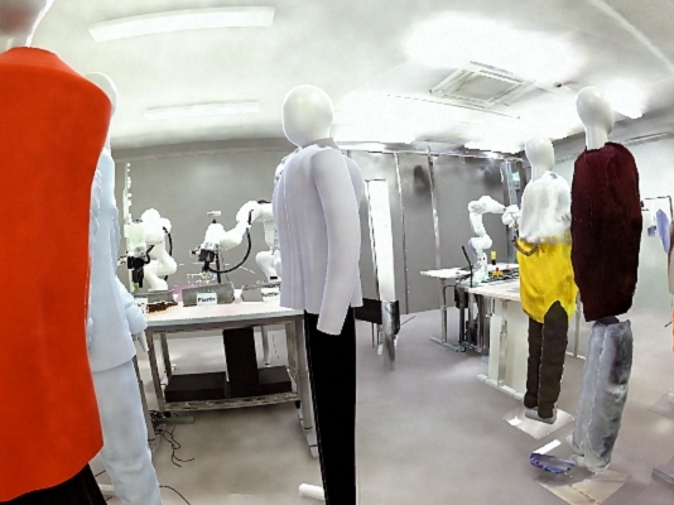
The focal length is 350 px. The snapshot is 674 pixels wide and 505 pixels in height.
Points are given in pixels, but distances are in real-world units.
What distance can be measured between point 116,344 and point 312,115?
0.903 meters

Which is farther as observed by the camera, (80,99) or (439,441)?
(439,441)

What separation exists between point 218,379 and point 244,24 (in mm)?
2477

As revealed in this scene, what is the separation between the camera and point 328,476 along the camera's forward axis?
39.59 inches

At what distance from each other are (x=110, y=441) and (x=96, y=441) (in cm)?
46.7

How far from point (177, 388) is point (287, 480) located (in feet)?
3.577

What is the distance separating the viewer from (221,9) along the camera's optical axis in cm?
170.7

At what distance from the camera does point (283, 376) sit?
2.329 m

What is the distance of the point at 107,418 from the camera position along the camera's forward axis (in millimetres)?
736

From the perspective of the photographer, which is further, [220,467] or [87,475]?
[220,467]

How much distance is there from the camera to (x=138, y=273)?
4.909ft

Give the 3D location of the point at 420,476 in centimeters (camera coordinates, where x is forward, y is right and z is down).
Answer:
(140.8, 42.4, 108.8)

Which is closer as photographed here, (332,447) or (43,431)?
(43,431)

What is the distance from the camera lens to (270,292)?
6.113 feet

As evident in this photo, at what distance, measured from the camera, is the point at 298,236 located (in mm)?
999

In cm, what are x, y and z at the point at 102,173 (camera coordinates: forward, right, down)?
(77.0, -63.2, -21.9)

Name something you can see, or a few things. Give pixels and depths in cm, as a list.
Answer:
- grey fabric basket (225, 298): 180.7 cm

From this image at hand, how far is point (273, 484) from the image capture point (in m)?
1.409
